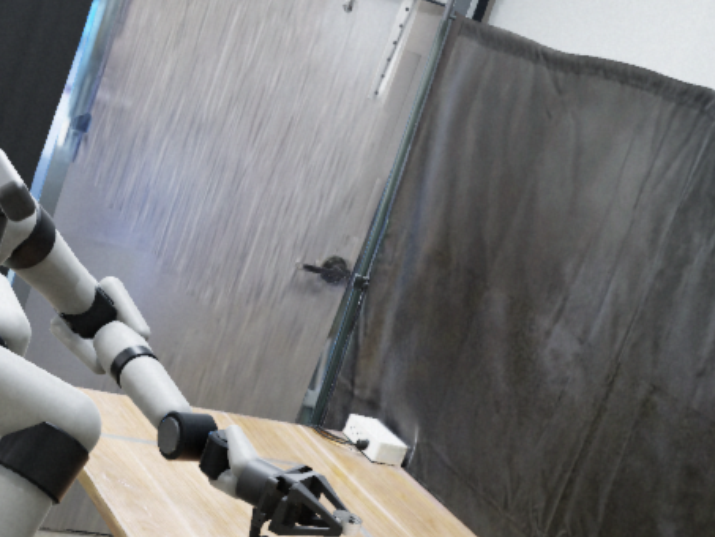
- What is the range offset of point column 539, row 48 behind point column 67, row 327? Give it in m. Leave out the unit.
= 0.69
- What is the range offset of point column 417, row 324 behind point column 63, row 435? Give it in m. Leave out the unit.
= 1.29
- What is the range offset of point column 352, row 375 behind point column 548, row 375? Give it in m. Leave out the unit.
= 0.49
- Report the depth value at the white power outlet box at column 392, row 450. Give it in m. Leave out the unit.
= 2.63
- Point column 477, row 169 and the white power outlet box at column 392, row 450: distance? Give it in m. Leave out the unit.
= 0.58
